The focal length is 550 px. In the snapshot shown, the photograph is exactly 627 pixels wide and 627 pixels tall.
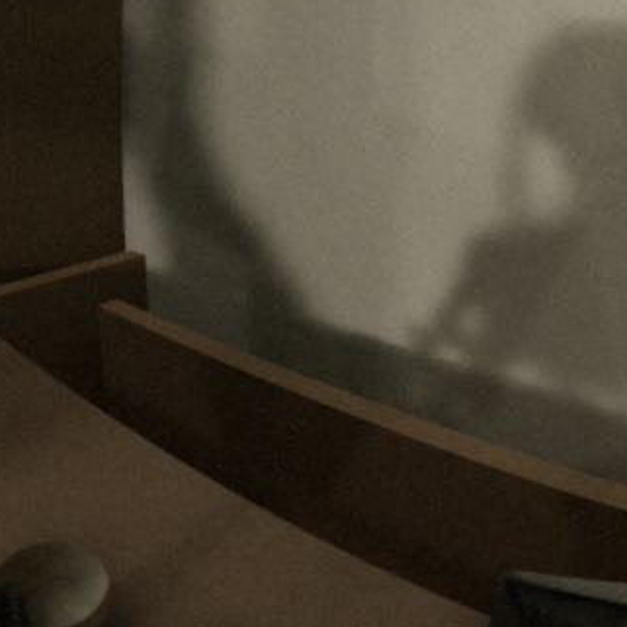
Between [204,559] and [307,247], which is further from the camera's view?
[307,247]

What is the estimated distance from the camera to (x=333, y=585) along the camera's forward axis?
118 millimetres

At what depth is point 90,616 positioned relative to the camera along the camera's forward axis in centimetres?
8.0

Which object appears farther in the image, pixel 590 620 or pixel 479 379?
pixel 479 379

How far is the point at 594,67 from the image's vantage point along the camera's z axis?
0.203 meters

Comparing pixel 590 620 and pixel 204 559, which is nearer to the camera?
pixel 590 620

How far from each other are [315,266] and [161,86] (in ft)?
0.550

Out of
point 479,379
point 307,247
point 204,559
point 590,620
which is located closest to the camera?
point 590,620

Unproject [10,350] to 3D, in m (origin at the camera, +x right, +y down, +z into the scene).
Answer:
(-0.126, 0.018, 0.208)

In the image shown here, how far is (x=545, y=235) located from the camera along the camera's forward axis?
240 millimetres

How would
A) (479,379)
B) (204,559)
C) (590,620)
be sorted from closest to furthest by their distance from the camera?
(590,620), (204,559), (479,379)

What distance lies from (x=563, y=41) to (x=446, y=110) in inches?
2.61

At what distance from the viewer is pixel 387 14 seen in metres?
0.247

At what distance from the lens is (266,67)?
29.6cm

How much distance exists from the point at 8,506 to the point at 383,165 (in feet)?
0.752

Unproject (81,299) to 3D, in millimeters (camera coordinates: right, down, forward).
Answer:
(-163, -8, 366)

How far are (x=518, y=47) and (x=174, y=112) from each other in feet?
0.748

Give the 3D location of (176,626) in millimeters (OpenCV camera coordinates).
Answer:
(-28, 67, 103)

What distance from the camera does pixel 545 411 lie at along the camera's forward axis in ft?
0.868

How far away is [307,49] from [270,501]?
0.872 feet

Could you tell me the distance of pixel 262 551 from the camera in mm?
127

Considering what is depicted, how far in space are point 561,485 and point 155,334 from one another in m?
0.254

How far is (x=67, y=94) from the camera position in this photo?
33.2 centimetres
